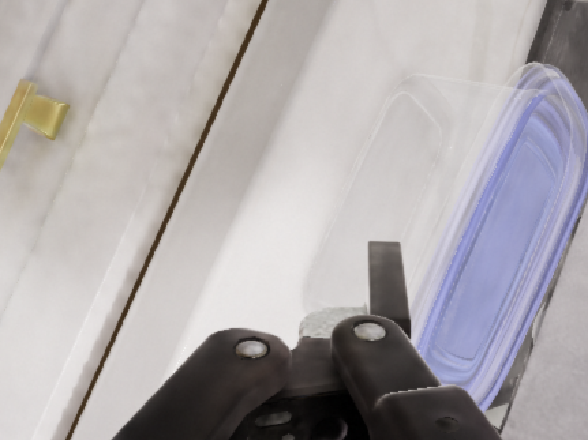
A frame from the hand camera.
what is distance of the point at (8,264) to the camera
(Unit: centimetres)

39.4

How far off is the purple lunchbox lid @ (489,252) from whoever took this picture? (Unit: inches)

13.2

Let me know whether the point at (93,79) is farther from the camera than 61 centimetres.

No

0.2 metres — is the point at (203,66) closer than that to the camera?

No

